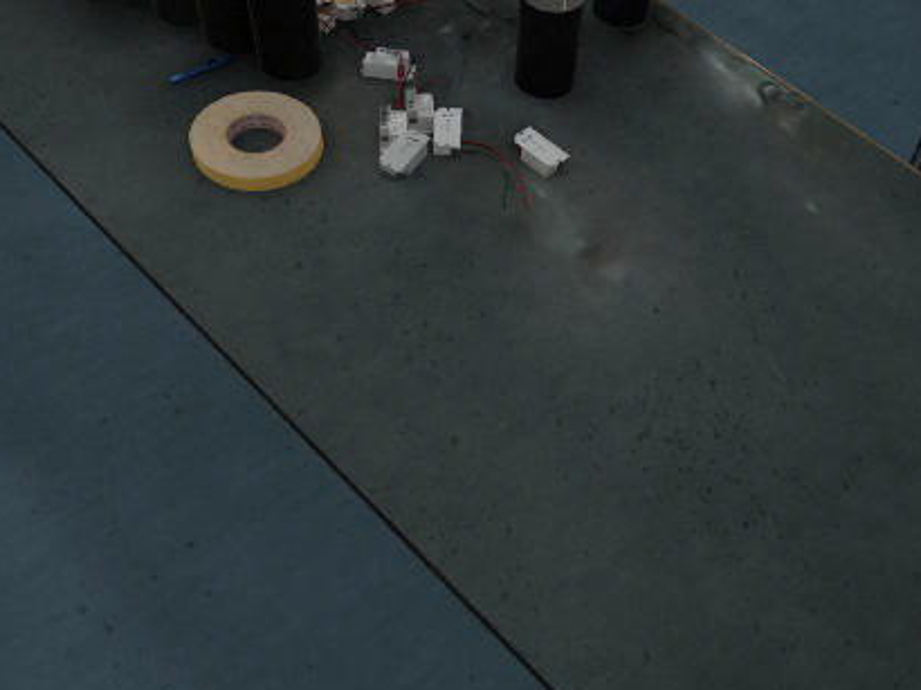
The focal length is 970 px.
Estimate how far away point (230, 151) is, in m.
1.462
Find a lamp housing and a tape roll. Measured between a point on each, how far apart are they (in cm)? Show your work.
Lamp housing: at (279, 21), depth ~ 150.4 cm
Tape roll: at (205, 140), depth ~ 146.9 cm
Gap across the image ~ 21.8 cm
Depth gap = 150.4 - 146.9 = 3.5 cm
Straight-line distance = sqrt(gap across the image**2 + depth gap**2) = sqrt(21.8**2 + 3.5**2) = 22.1 cm
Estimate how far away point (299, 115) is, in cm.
152.0
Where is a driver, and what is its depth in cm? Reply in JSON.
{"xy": [409, 142], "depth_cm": 150.9}
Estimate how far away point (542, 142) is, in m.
1.543
